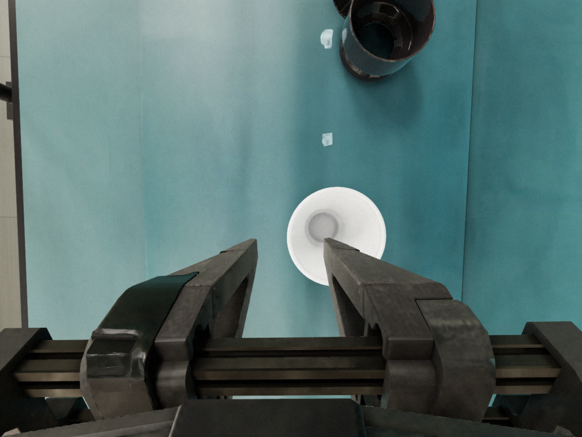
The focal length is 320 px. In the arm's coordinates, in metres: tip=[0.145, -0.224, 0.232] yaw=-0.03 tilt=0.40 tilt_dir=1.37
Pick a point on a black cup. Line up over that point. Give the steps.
Black cup: pixel (413, 34)
Where the gripper would land: (282, 218)
Gap right in the image: about 0.126 m
Gap up in the image: about 0.173 m
Image right, in the arm's axes = (cos(yaw), sin(yaw)) = (cos(-0.03), sin(-0.03)) = (1.000, -0.030)
Image up, in the arm's axes = (-sin(yaw), cos(yaw)) = (0.030, 1.000)
Move = gap right * image right + gap up * image up = 0.126 * (1.000, -0.030) + 0.173 * (0.030, 1.000) = (0.131, 0.169) m
Goal = tip + move = (0.145, -0.224) + (0.131, 0.169) = (0.276, -0.055) m
Length of the move = sqrt(0.131^2 + 0.169^2) = 0.214 m
Lined up before moving (within 0.02 m)? 0.214 >= 0.02, so no
